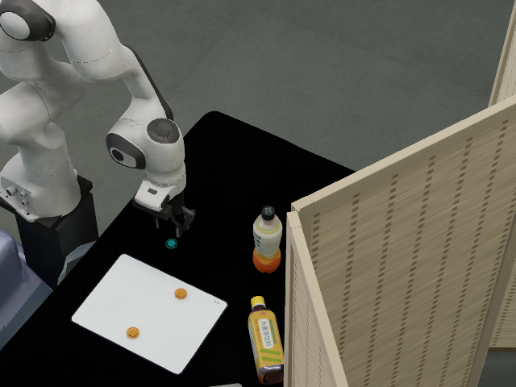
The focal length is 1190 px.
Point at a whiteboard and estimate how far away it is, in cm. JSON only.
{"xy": [138, 301], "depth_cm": 275.5}
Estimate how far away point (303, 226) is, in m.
1.722
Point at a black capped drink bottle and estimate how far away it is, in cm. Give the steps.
Pixel: (268, 260)
Edge pixels: (254, 243), (279, 243)
Size in the image = 279 - 254 = 25 px
True size ≈ 5.6 cm
Depth = focal length × true size / size in the image = 1190 × 5.6 / 25 = 266.6 cm
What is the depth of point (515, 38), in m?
2.349
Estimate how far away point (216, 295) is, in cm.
276.5
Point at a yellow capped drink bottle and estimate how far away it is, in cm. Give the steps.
Pixel: (273, 355)
Edge pixels: (251, 346), (280, 340)
Size in the image = √((280 - 251)² + (346 - 340)²) = 30 px
True size ≈ 6.5 cm
Depth = focal length × true size / size in the image = 1190 × 6.5 / 30 = 257.8 cm
